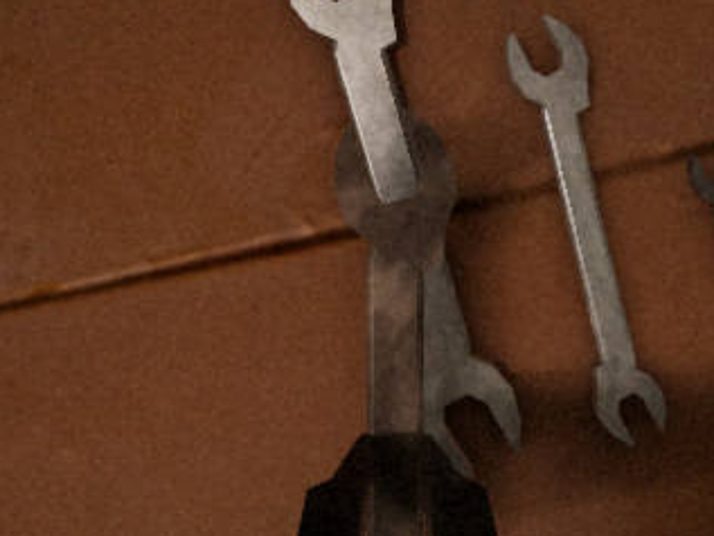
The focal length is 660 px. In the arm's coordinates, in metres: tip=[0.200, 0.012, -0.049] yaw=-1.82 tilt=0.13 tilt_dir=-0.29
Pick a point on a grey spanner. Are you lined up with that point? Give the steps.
Grey spanner: pixel (384, 120)
Where the gripper would land: (394, 390)
Error right in the picture ≈ -0.004 m
Error up in the picture ≈ 0.087 m
Picture right, in the arm's axes = (cos(yaw), sin(yaw)) = (cos(-1.82), sin(-1.82)) = (-0.247, -0.969)
Picture up, in the arm's axes = (-sin(yaw), cos(yaw)) = (0.969, -0.247)
Move = error right · picture right + error up · picture up = -0.004 · (-0.247, -0.969) + 0.087 · (0.969, -0.247) = (0.085, -0.018) m
New position = tip + move = (0.200, 0.012) + (0.085, -0.018) = (0.285, -0.006) m
Length of the move = √(0.085² + (-0.018)²) = 0.087 m
Lined up (within 0.02 m)? 0.087 ≥ 0.02, so no
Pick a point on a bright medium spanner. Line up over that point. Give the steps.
Bright medium spanner: pixel (561, 84)
Where the gripper would land: (394, 390)
Error right in the picture ≈ 0.051 m
Error up in the picture ≈ 0.099 m
Picture right, in the arm's axes = (cos(yaw), sin(yaw)) = (cos(-1.82), sin(-1.82)) = (-0.247, -0.969)
Picture up, in the arm's axes = (-sin(yaw), cos(yaw)) = (0.969, -0.247)
Move = error right · picture right + error up · picture up = 0.051 · (-0.247, -0.969) + 0.099 · (0.969, -0.247) = (0.083, -0.074) m
New position = tip + move = (0.200, 0.012) + (0.083, -0.074) = (0.283, -0.062) m
Length of the move = √(0.083² + (-0.074)²) = 0.111 m
Lined up to begin with (within 0.02 m)? 0.111 ≥ 0.02, so no
